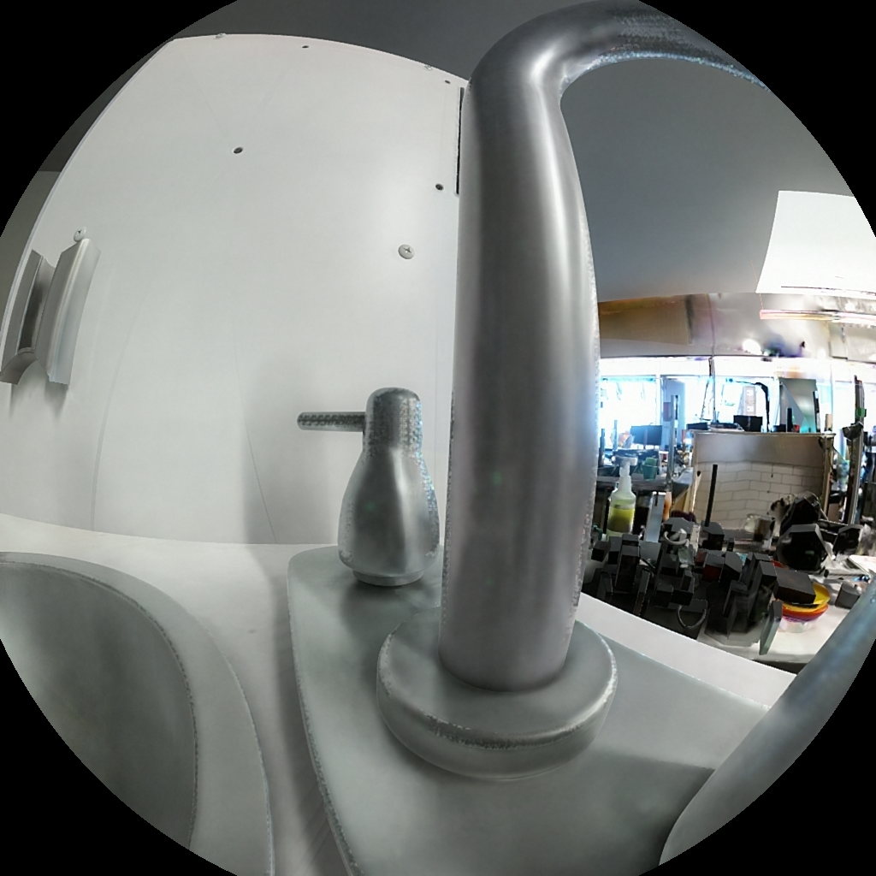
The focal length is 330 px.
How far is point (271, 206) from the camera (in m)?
0.127
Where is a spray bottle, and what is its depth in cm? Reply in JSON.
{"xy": [618, 528], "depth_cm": 89.5}
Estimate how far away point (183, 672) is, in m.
0.042
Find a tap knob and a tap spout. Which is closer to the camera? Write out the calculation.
Tap knob: pixel (404, 507), depth ≈ 7.5 cm
Tap spout: pixel (529, 505), depth ≈ 3.2 cm
Depths: 3.2 < 7.5
Answer: tap spout
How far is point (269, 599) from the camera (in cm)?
8.7
